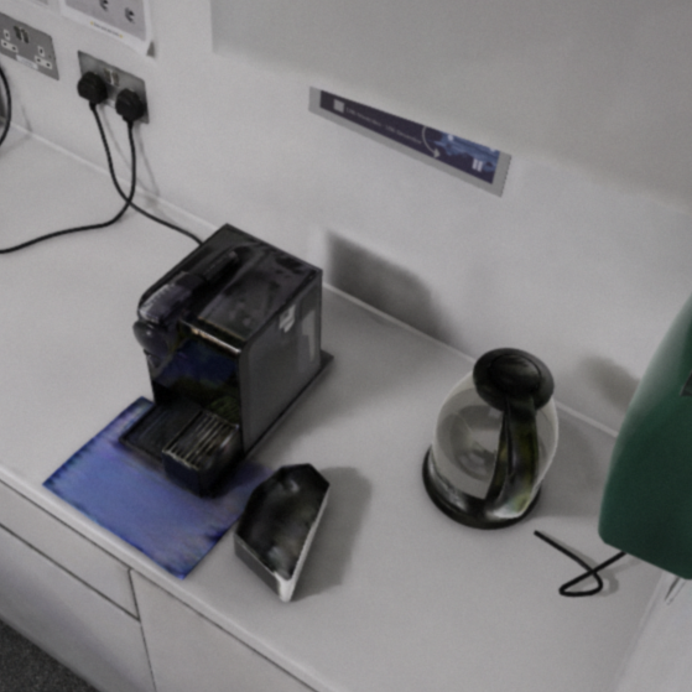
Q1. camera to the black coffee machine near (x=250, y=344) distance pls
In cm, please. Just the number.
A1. 120

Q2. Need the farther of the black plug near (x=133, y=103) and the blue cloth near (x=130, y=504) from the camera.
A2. black plug

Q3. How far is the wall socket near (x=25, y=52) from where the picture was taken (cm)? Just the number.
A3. 167

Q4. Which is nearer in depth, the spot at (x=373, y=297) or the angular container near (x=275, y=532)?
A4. angular container near (x=275, y=532)

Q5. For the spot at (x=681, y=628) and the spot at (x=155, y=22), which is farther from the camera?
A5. spot at (x=155, y=22)

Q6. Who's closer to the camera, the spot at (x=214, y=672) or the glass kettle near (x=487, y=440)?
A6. glass kettle near (x=487, y=440)

